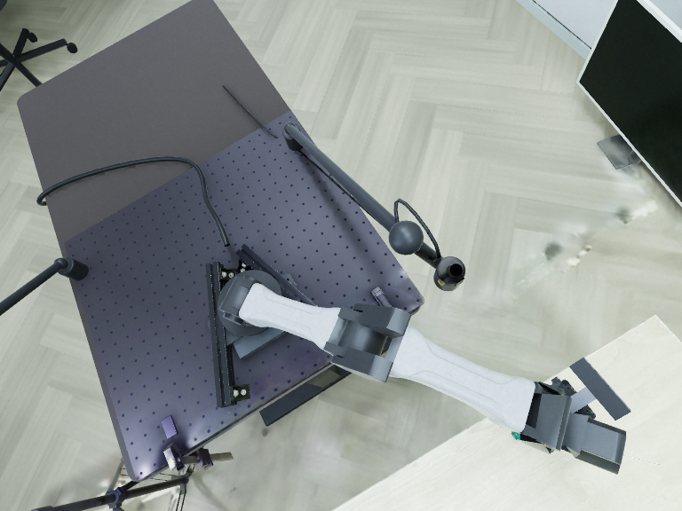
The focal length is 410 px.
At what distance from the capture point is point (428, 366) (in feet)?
1.660

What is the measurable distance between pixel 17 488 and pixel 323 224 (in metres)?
1.689

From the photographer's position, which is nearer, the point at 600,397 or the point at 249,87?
the point at 600,397

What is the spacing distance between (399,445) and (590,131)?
58.87 inches

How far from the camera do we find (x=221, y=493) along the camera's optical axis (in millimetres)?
1464

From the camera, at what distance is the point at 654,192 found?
5.273ft

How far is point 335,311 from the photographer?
603 millimetres

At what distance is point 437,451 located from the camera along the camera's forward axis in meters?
0.786

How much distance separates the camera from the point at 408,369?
0.502 metres

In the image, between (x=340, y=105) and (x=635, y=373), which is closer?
(x=635, y=373)

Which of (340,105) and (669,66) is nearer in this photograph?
(669,66)

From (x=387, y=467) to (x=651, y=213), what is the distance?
1367 mm

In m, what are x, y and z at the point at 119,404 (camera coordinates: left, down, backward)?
(0.455, 0.306, -0.849)

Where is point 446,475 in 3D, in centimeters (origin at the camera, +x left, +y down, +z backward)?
(-19.6, 41.0, -76.8)

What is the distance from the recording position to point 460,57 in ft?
6.626

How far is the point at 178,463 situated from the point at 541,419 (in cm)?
62.4

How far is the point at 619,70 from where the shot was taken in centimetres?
145.4

